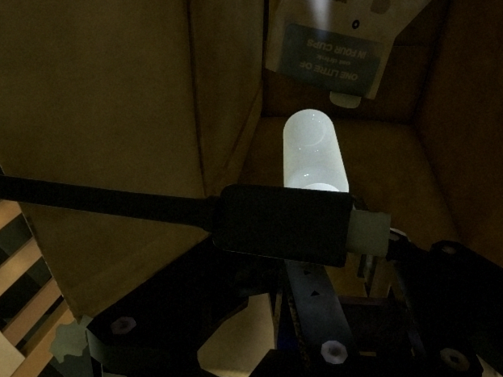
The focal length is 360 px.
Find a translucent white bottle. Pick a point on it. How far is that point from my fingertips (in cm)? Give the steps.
Where the fingertips would meet: pixel (319, 212), depth ≈ 17.4 cm
Translucent white bottle: pixel (308, 154), depth ≈ 18.5 cm
Ahead = object depth − fingertip depth = 18.5 − 17.4 = 1.1 cm
Right of the fingertips ≈ -0.4 cm
Down from the fingertips ≈ -2.9 cm
Total distance = √(ahead² + right² + down²) = √(1.1² + (-0.4)² + (-2.9)²) = 3.1 cm
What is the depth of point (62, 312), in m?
0.518
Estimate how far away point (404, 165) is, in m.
0.294
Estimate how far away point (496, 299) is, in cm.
10.9
